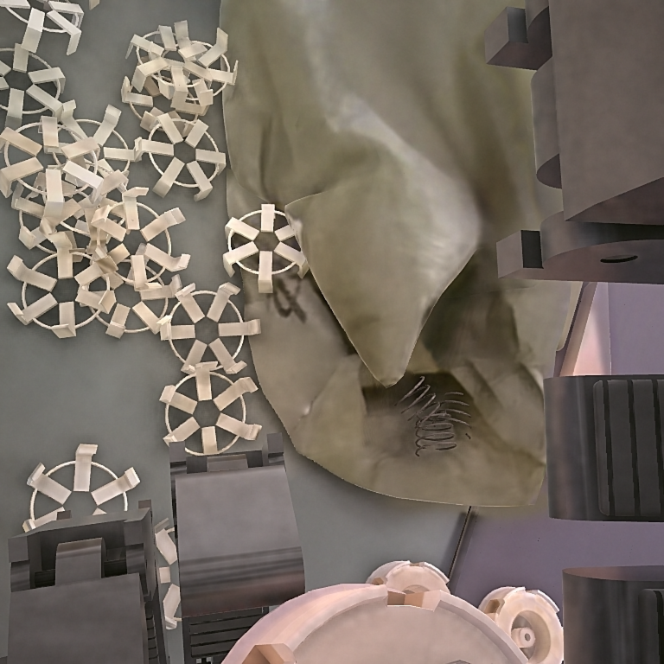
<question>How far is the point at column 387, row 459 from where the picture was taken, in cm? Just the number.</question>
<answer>49.3</answer>
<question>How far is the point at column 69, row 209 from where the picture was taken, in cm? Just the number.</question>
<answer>44.3</answer>
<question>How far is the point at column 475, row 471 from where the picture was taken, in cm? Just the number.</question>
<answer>49.4</answer>
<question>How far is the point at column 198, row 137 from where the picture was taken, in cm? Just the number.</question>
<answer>52.1</answer>
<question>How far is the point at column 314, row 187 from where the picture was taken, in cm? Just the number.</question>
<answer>50.7</answer>
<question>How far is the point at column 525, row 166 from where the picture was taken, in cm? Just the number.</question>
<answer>52.3</answer>
